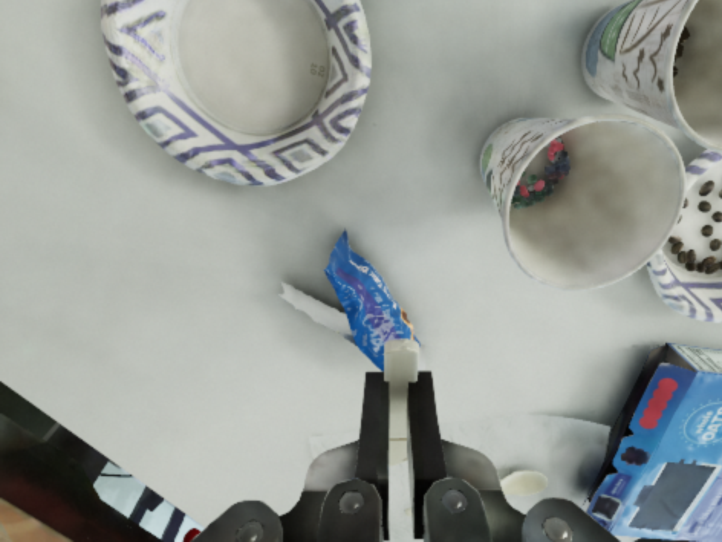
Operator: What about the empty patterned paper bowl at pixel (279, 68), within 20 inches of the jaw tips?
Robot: Yes.
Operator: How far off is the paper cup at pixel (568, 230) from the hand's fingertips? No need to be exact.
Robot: 7 inches.
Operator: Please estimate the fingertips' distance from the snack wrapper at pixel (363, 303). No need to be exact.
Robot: 7 inches.
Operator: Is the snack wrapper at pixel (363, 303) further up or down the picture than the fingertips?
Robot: Up.
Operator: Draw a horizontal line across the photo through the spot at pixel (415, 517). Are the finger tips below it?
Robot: No.
